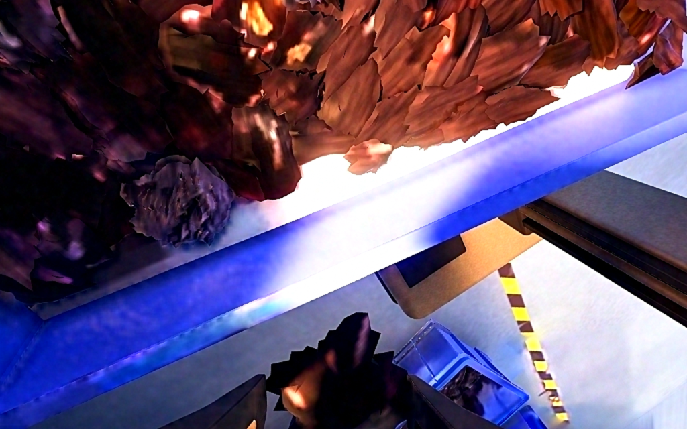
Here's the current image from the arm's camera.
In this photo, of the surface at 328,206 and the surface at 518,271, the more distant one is the surface at 518,271.
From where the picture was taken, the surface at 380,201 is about thirty centimetres away.
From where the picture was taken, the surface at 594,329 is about one hundred fifty centimetres away.
